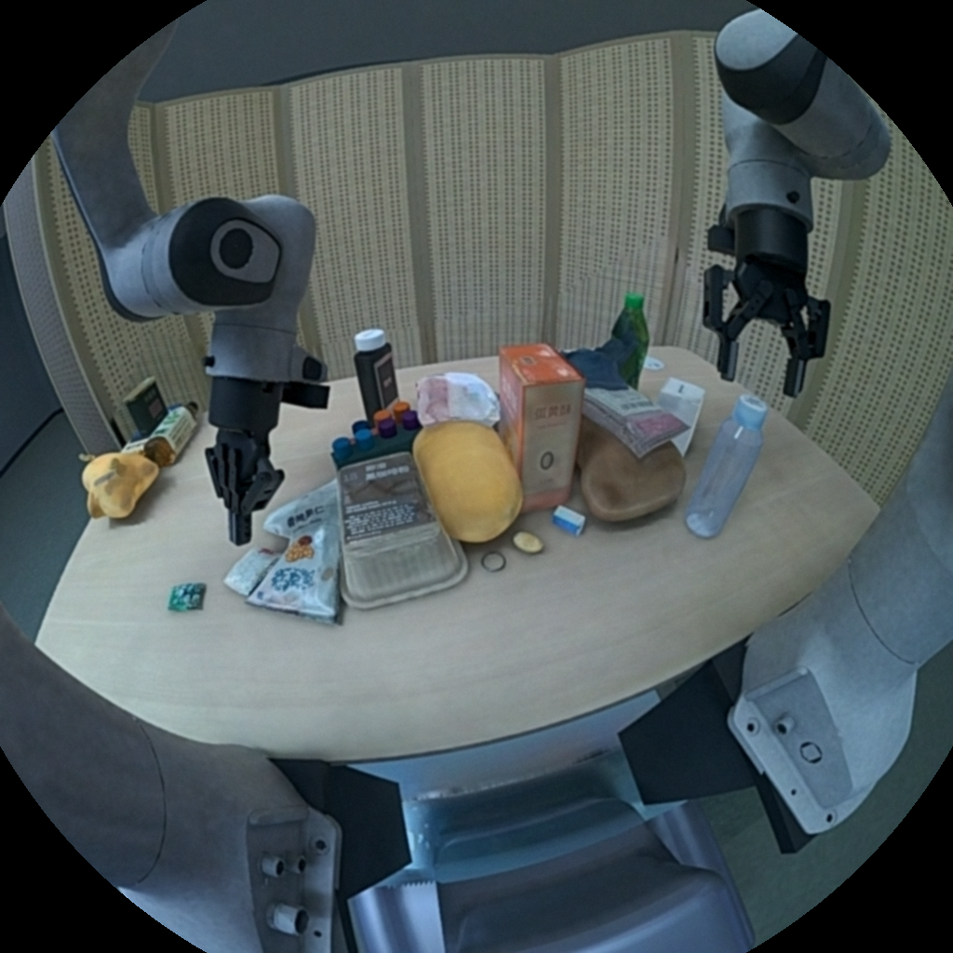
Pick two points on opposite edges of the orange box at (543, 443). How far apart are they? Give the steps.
Real size ≈ 18.6 cm
Edge pixels: (542, 343), (544, 508)
Size in the image = √((544 − 542)² + (508 − 343)²) = 165 px
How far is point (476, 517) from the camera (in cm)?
35.1
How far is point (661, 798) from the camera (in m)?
0.340
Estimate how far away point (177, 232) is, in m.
0.160
